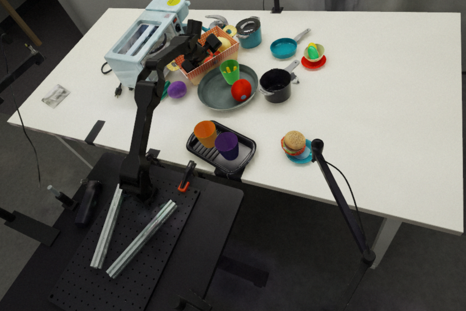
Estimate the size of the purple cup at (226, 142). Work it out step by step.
True span ≈ 9.5 cm
Opposite edges: (226, 132), (226, 159)
Apparent span = 159 - 132 = 27 px
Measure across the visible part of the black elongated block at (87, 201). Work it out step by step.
True span ≈ 16.2 cm
Opposite edges: (84, 227), (91, 180)
Apparent span = √((91 - 84)² + (227 - 180)²) = 48 px
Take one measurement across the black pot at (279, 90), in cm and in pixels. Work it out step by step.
True span ≈ 11.6 cm
Opposite edges: (262, 75), (291, 83)
Apparent span = √((291 - 262)² + (83 - 75)²) = 30 px
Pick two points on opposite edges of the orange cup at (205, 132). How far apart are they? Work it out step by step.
True span ≈ 9.4 cm
Opposite edges: (205, 120), (205, 146)
Apparent span = 146 - 120 = 26 px
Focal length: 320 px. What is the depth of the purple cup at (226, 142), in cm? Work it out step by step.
Distance from the camera = focal length · true span / apparent span = 320 · 9.5 / 27 = 112.6 cm
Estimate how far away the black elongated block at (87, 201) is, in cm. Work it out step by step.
Distance from the camera = focal length · true span / apparent span = 320 · 16.2 / 48 = 108.0 cm
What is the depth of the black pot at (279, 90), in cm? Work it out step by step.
Distance from the camera = focal length · true span / apparent span = 320 · 11.6 / 30 = 123.7 cm
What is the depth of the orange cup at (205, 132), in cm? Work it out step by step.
Distance from the camera = focal length · true span / apparent span = 320 · 9.4 / 26 = 115.7 cm
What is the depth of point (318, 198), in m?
0.96
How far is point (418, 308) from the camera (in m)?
1.36
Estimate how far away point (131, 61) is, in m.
1.25
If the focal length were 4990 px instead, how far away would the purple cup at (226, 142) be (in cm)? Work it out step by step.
Distance from the camera = focal length · true span / apparent span = 4990 · 9.5 / 27 = 1755.7 cm
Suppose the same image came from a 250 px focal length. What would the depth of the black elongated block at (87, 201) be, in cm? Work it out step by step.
Distance from the camera = focal length · true span / apparent span = 250 · 16.2 / 48 = 84.4 cm
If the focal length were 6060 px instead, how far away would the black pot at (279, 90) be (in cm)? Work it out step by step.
Distance from the camera = focal length · true span / apparent span = 6060 · 11.6 / 30 = 2343.2 cm
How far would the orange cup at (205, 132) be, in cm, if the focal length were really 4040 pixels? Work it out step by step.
Distance from the camera = focal length · true span / apparent span = 4040 · 9.4 / 26 = 1460.6 cm
